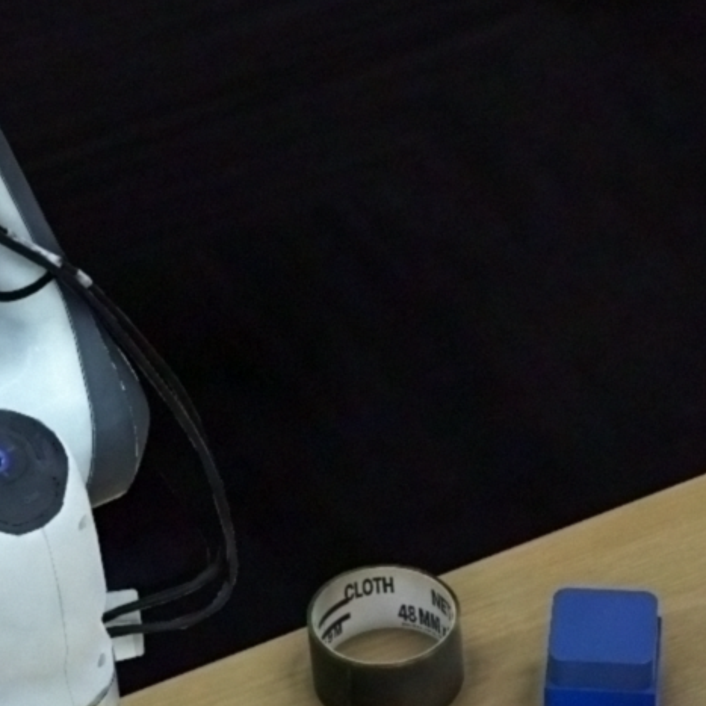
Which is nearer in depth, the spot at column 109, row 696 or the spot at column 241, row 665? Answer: The spot at column 109, row 696 is closest.
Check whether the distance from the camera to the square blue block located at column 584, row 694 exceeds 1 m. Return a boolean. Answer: True
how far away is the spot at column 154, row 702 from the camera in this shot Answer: 2.23 m.
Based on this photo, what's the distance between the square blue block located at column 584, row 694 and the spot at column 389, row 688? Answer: ~0.11 m
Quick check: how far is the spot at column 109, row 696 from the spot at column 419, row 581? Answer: Around 0.46 m, point to point.
